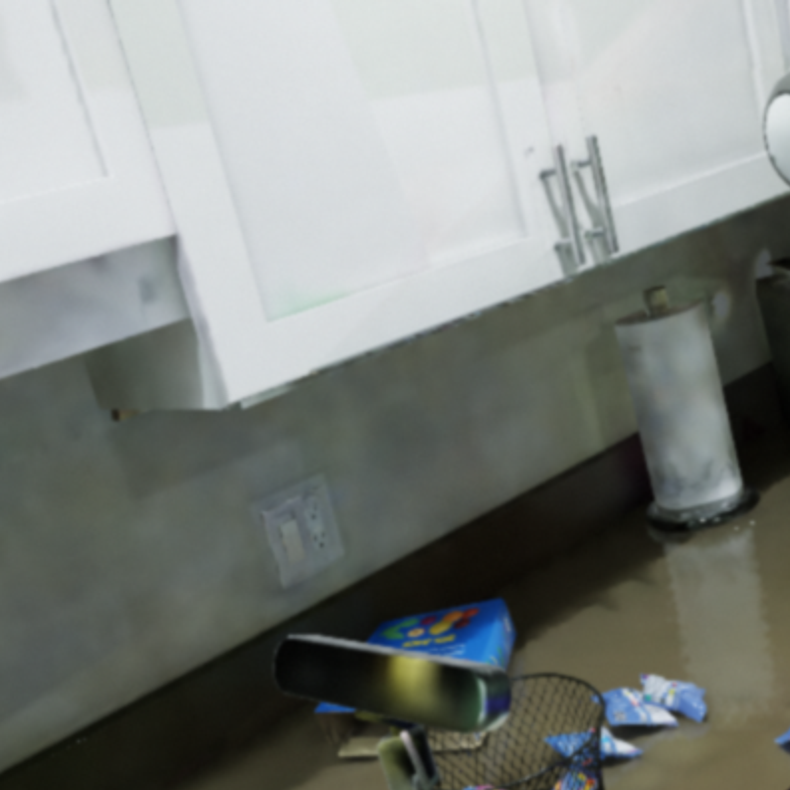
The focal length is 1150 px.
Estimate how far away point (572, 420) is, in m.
1.746
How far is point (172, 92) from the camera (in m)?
0.965
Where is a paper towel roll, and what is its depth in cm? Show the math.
Position in the image: (693, 412)
Edges: (658, 313), (703, 512)
Span in the image = sqrt((703 - 658)^2 + (512 - 313)^2) = 204 px
Actual span: about 29.7 cm
Distance = focal length * actual span / span in the image = 1150 * 29.7 / 204 = 167.4 cm
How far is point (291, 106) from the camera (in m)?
1.044
